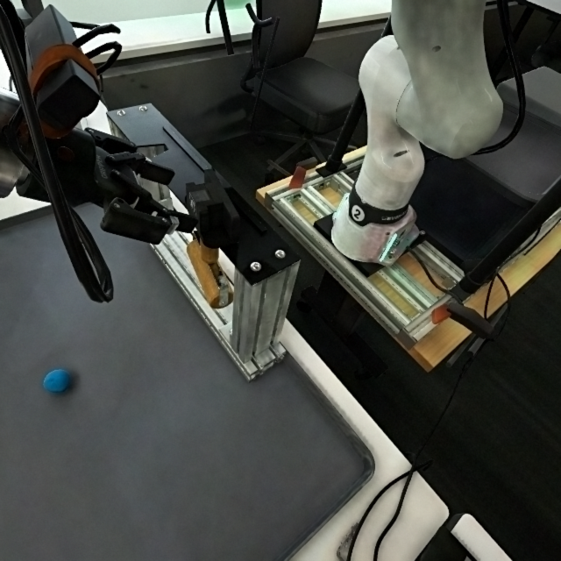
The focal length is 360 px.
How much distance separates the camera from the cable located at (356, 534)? 51 centimeters or so.
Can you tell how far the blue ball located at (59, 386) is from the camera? Looks like 57 centimeters.
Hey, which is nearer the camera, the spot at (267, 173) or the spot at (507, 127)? The spot at (507, 127), it seems.
